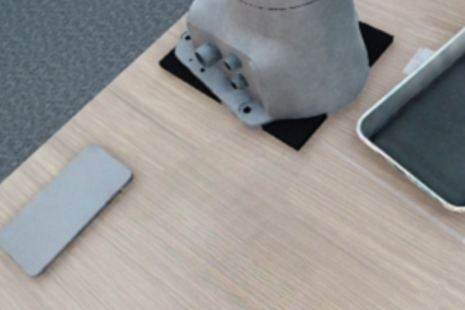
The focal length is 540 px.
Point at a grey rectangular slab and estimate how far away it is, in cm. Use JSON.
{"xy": [106, 179], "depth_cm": 54.3}
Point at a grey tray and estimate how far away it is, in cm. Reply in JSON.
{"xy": [396, 101], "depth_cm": 52.9}
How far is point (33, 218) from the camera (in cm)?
53.1
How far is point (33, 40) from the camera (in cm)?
178.7
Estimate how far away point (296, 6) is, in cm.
43.7
